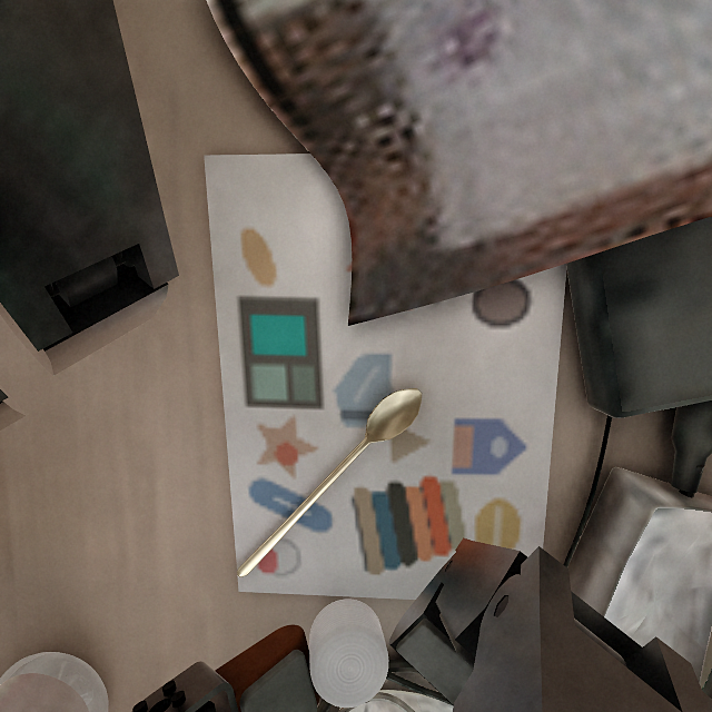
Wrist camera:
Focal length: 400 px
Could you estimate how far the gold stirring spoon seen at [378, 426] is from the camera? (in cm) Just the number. 20.1
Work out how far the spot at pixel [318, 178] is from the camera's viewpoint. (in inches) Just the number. 7.4
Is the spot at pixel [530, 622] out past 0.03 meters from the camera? yes
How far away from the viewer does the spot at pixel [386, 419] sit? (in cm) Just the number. 20.1
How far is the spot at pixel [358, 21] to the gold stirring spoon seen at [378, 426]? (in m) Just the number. 0.183
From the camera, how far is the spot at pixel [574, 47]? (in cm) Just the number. 15.3
